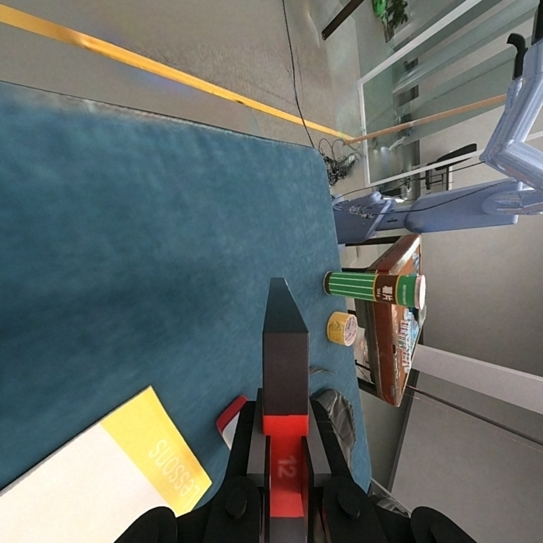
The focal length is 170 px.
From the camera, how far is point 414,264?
54.34 inches

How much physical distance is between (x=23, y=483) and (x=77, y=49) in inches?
50.46

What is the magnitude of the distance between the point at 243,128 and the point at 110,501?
157.0 centimetres

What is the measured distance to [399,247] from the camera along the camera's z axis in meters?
1.273

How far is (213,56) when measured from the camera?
3.356 feet

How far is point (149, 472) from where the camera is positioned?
0.214m

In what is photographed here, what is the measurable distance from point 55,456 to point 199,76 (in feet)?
4.971

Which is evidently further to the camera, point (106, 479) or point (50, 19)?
point (50, 19)

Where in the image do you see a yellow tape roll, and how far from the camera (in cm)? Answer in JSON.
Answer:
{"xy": [339, 322], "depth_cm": 48.1}

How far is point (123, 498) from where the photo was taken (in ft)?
0.649

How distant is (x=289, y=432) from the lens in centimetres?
6.1

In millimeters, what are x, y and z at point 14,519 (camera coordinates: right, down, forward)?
(-218, 211, 148)

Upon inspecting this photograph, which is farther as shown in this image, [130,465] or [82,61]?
[82,61]

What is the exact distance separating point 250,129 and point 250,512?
1578mm

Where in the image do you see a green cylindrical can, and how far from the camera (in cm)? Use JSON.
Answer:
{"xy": [359, 284], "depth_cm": 40.7}

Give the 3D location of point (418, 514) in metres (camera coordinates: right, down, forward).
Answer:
(0.035, 0.057, 0.041)

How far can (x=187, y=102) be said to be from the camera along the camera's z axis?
0.941m

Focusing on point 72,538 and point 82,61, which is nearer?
point 72,538

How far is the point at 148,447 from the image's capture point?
8.40 inches
